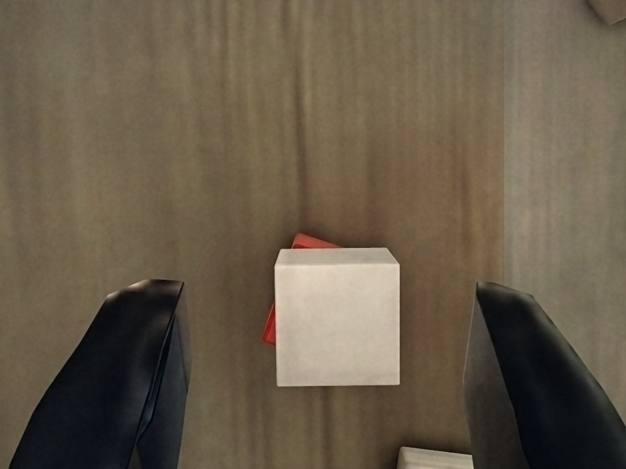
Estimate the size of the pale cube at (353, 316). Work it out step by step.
Real span ≈ 2.8 cm
Edges: (275, 317), (399, 316)
Span in pixels = sqrt((399 - 275)^2 + (317 - 316)^2) = 124 px
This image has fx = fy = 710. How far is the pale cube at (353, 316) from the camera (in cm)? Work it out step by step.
Distance = focal length * real span / span in pixels = 710 * 2.8 / 124 = 16.0 cm
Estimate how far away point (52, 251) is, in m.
0.218
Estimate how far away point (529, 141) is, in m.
0.214
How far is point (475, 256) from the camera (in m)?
0.217
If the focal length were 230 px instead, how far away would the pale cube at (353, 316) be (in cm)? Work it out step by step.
Distance = focal length * real span / span in pixels = 230 * 2.8 / 124 = 5.2 cm
